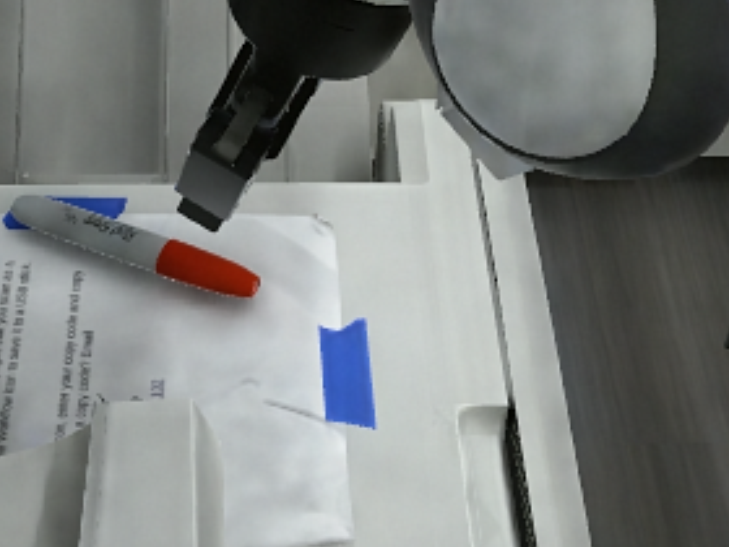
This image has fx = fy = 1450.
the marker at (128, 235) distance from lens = 74.2 cm
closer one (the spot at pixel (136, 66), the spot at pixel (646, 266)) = the spot at pixel (136, 66)
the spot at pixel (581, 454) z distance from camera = 188.0 cm
